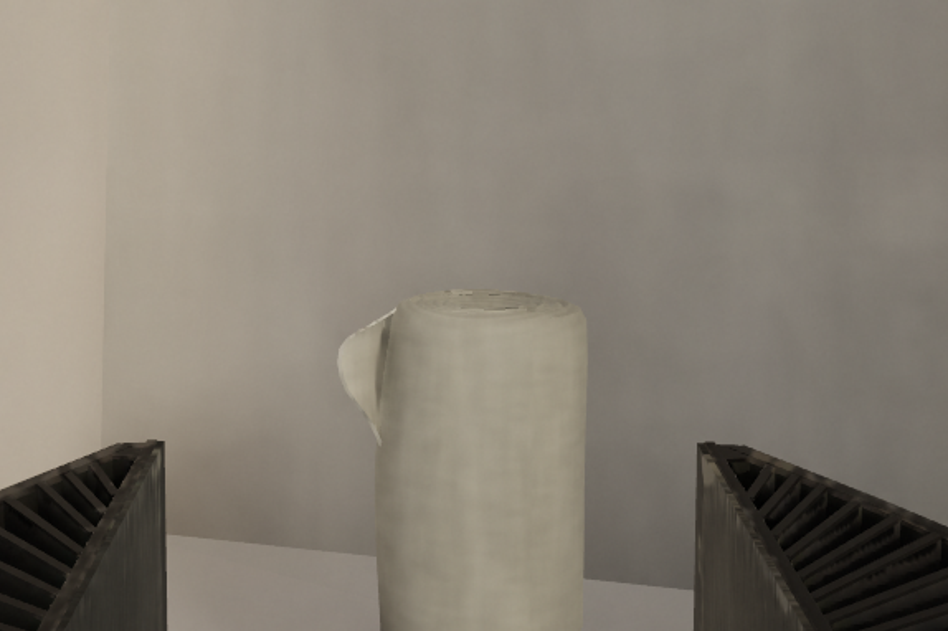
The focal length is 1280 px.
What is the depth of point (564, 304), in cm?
22.5
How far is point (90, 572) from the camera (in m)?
0.10
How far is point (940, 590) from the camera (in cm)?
9.8
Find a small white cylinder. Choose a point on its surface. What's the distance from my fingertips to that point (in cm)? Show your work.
Where the fingertips would meet: pixel (430, 541), depth ≈ 13.1 cm
Small white cylinder: pixel (478, 408), depth ≈ 21.0 cm
Ahead = object depth − fingertip depth = 21.0 − 13.1 = 7.9 cm
Right of the fingertips ≈ 0.9 cm
Down from the fingertips ≈ 0.1 cm
Straight-line distance = √(ahead² + right² + down²) = √(7.9² + 0.9² + 0.1²) = 8.0 cm
